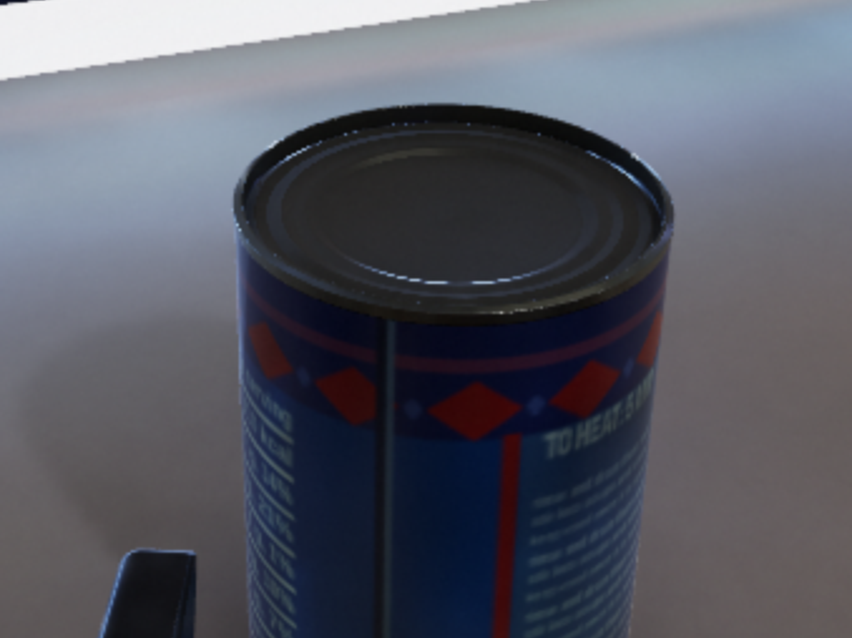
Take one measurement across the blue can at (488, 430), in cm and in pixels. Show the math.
Real span ≈ 6.9 cm
Edge pixels: (241, 430), (650, 430)
Span in pixels = 650 - 241 = 409 px
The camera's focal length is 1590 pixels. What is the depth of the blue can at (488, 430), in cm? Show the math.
Distance from the camera = focal length · real span / span in pixels = 1590 · 6.9 / 409 = 26.8 cm
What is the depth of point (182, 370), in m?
0.422
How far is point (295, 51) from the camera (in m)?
0.616
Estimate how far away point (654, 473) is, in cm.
38.2
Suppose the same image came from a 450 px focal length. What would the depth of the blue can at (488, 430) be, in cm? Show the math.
Distance from the camera = focal length · real span / span in pixels = 450 · 6.9 / 409 = 7.6 cm
